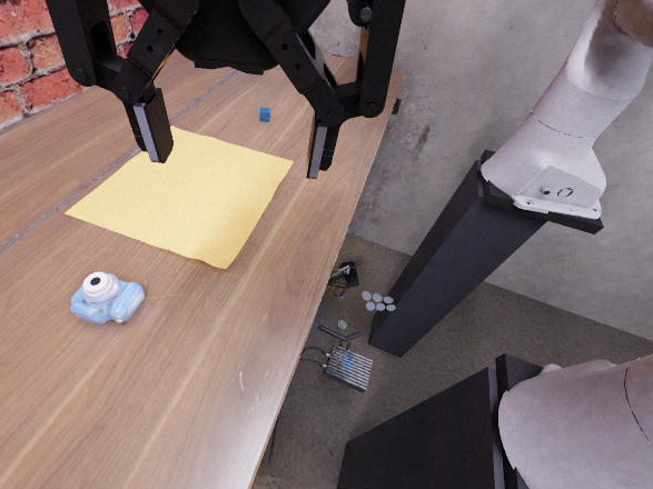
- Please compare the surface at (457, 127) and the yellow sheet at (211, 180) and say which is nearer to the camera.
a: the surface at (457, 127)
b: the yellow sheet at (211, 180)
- b
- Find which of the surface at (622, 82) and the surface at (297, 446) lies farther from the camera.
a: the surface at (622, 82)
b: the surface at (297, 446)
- b
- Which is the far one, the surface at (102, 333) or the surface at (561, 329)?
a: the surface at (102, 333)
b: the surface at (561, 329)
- b
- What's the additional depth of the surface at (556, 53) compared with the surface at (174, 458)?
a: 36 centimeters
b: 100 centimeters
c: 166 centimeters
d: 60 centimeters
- d
